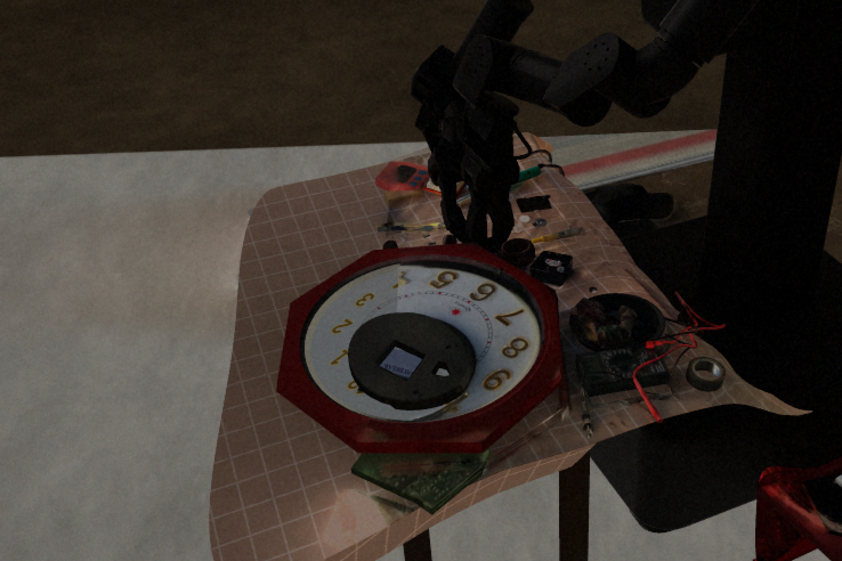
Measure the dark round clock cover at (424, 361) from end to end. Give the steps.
Actual size ≈ 18.4 cm
Edges: (348, 361), (475, 361)
Size in pixels = 475 - 348 = 127 px
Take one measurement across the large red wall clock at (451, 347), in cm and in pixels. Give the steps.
Actual size ≈ 41.0 cm
Edges: (283, 347), (560, 347)
Size in pixels = 560 - 283 = 277 px
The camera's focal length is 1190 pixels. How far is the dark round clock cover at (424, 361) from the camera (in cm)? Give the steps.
Distance = focal length × actual size / size in pixels = 1190 × 18.4 / 127 = 172.4 cm
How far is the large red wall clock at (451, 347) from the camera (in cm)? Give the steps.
Distance = focal length × actual size / size in pixels = 1190 × 41.0 / 277 = 176.1 cm
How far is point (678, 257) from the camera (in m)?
2.407
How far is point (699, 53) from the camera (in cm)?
156.0
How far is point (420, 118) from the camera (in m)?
2.124
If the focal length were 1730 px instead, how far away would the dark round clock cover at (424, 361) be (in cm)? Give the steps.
Distance = focal length × actual size / size in pixels = 1730 × 18.4 / 127 = 250.6 cm
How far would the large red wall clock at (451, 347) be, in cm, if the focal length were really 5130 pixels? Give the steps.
Distance = focal length × actual size / size in pixels = 5130 × 41.0 / 277 = 759.3 cm
